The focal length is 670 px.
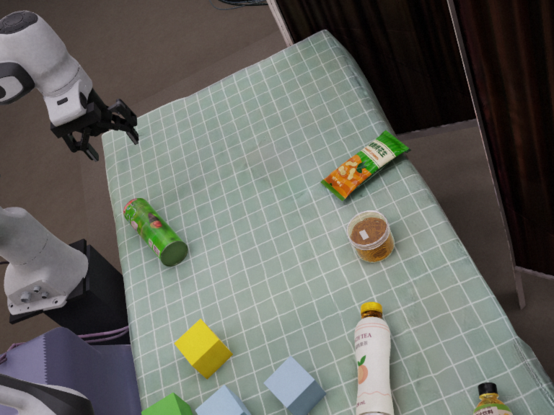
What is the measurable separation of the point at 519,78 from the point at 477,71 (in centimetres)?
7.6

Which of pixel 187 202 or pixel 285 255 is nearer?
pixel 285 255

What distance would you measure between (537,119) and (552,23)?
24.2cm

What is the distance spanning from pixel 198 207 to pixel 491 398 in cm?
82.3

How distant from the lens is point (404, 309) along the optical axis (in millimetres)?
1266

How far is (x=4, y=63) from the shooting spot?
1.15m

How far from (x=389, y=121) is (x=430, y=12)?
428mm

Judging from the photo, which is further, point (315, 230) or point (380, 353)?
point (315, 230)

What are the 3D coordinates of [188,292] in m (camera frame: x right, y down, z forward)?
(-0.195, 0.188, 1.476)

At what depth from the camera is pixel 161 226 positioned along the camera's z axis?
1.54m

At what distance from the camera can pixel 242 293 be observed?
4.667 ft

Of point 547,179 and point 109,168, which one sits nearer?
point 547,179

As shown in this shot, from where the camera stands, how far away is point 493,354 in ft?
3.78

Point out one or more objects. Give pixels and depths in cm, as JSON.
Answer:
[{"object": "green canister", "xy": [169, 242], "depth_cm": 149.5}, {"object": "white drink bottle", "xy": [366, 340], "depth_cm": 118.7}, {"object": "blue cube", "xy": [283, 385], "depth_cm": 118.6}, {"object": "yellow cube", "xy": [198, 344], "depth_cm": 130.2}]

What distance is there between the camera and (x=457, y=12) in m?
1.14

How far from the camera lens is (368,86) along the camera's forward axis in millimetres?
1701

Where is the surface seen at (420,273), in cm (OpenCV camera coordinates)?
(27.8, 12.8, 129.7)

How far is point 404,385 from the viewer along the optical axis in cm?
117.8
